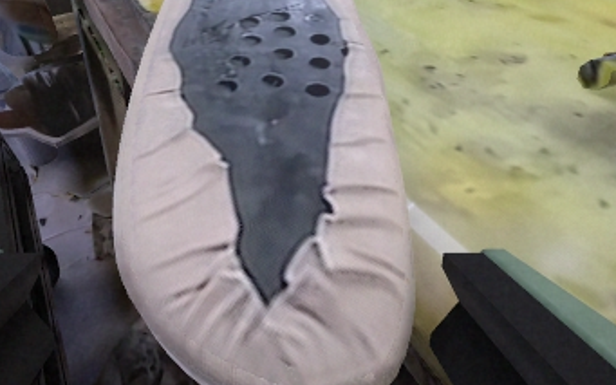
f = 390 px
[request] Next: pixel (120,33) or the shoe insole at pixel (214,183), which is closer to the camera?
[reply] The shoe insole at pixel (214,183)
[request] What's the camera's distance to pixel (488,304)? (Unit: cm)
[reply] 6.7 centimetres
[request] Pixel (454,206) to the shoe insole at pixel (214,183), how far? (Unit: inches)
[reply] 3.0 inches
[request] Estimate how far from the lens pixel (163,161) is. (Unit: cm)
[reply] 9.9 centimetres
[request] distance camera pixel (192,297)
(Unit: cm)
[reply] 7.6 centimetres
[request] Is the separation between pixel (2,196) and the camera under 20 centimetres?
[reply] No
